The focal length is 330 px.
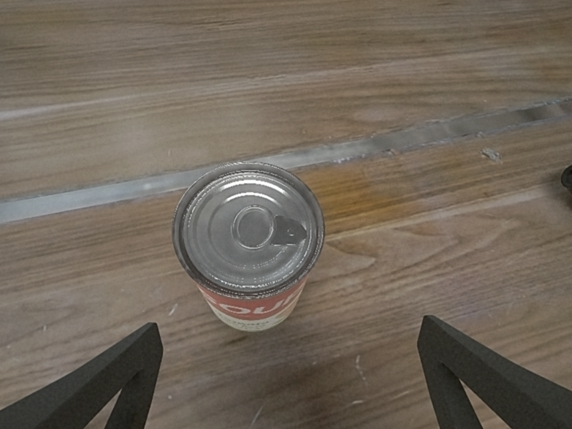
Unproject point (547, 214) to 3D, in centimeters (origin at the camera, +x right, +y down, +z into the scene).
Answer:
(22.1, 0.1, 28.6)

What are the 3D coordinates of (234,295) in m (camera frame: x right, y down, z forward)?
(-0.021, 0.033, 0.133)

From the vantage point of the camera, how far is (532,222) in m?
0.281

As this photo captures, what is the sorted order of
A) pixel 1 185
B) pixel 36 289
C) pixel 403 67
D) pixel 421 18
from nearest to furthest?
pixel 36 289
pixel 1 185
pixel 403 67
pixel 421 18

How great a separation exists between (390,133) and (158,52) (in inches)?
9.38

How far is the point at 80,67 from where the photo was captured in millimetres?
325

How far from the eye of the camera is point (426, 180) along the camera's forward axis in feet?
0.961

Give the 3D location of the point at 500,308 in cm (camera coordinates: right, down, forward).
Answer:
(15.8, 7.0, 24.4)

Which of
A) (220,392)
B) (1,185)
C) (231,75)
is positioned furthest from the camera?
(231,75)

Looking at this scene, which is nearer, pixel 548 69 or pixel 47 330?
pixel 47 330

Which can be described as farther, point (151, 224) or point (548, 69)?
point (548, 69)

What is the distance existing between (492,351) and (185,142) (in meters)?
0.271

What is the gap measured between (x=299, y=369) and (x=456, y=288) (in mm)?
132

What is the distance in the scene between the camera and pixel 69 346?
0.692 ft

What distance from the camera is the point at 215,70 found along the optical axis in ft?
1.102

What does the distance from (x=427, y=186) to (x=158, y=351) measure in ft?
0.831

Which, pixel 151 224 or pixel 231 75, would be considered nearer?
pixel 151 224

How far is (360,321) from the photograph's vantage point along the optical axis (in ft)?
0.762

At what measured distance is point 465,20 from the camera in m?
0.401

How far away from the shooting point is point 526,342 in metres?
0.234

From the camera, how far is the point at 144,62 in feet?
1.096

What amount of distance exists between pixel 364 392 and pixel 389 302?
6.4 centimetres

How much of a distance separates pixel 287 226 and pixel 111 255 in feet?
0.520
